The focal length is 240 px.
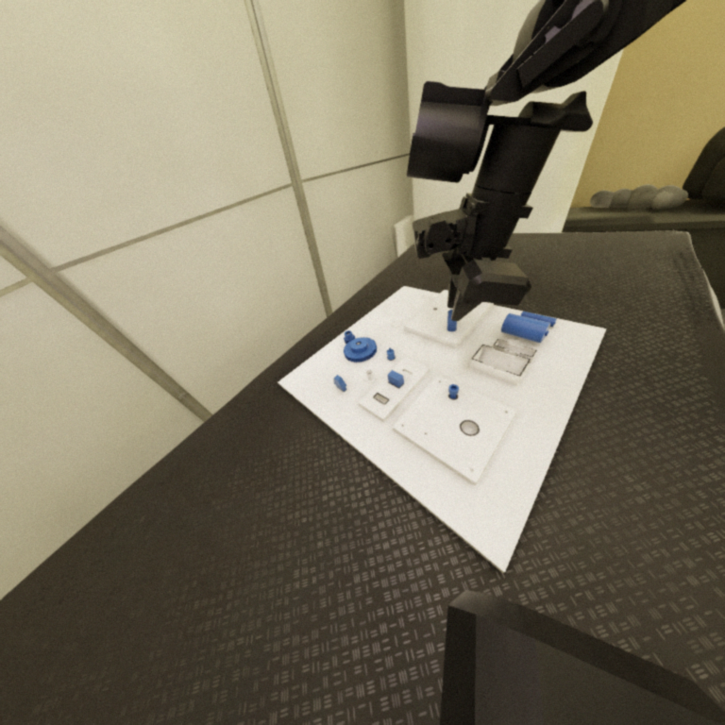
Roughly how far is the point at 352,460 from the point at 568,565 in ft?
0.715

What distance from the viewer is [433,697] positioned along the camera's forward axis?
167mm

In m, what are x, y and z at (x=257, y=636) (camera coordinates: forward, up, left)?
(0.205, -0.238, 0.091)

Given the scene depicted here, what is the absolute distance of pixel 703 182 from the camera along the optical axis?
1157mm

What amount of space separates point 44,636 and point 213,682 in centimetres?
20.0

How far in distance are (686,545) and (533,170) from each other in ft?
1.135

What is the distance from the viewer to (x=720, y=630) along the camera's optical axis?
6.42 inches

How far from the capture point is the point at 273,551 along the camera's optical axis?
24.8 centimetres

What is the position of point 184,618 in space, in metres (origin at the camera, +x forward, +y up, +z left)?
(0.223, -0.242, 0.168)

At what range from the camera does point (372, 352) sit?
419 millimetres

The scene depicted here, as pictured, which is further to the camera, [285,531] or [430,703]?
[285,531]

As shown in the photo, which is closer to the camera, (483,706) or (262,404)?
(483,706)

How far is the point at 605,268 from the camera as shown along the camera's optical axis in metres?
0.491

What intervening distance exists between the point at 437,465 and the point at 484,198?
0.951ft

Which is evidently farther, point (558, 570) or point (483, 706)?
point (558, 570)

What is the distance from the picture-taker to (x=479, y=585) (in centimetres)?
20.1

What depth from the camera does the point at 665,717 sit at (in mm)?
49
